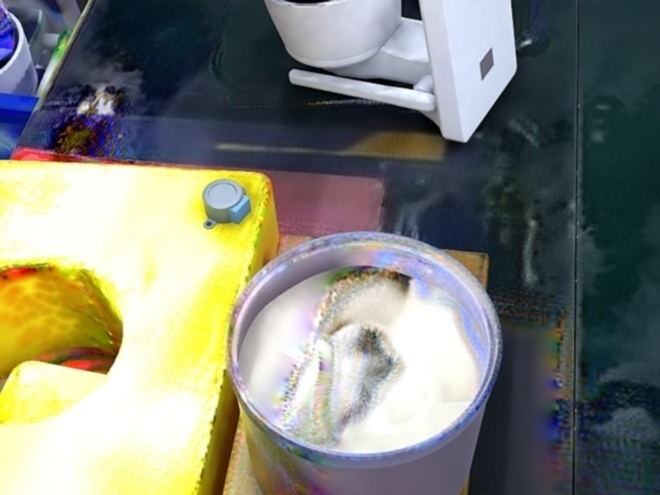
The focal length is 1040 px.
Comparing the grease tub near 386,415 with point 148,336, the object at greater depth is point 148,336.
Point 344,21 sits 777 mm from the camera.
The depth of point 67,9 is 1097 mm.
